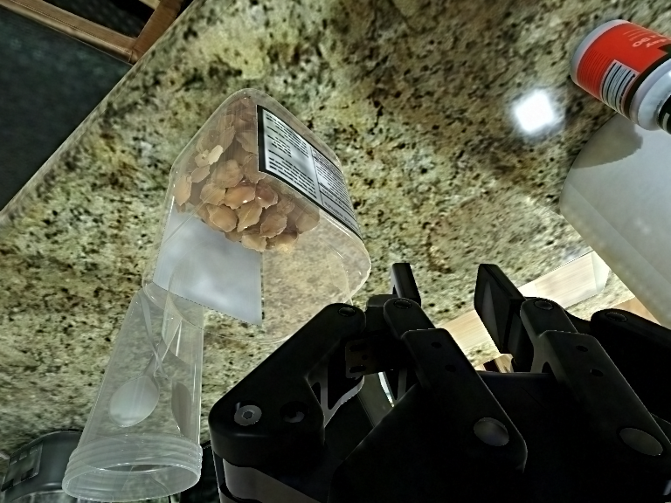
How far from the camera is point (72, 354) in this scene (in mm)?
482

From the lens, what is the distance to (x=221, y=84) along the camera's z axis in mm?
277

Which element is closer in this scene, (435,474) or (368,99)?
(435,474)

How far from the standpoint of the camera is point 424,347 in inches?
3.61

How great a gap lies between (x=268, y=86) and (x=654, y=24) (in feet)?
1.009

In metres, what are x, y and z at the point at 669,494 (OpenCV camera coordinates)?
(0.056, 0.041, 0.063)

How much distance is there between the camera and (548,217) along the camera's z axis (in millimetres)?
438

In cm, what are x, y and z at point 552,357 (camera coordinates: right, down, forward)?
(5.3, 2.6, 9.1)

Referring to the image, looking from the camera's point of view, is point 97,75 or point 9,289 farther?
point 97,75

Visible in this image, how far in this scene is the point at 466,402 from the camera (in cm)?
7.5

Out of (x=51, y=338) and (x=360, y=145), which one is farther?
(x=51, y=338)

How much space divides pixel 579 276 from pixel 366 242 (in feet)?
1.698

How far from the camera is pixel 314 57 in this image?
27.4 cm

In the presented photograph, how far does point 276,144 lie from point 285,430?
19.3cm

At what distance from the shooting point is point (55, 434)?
0.608 m

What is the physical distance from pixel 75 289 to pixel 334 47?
35.9 centimetres

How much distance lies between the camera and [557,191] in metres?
0.410
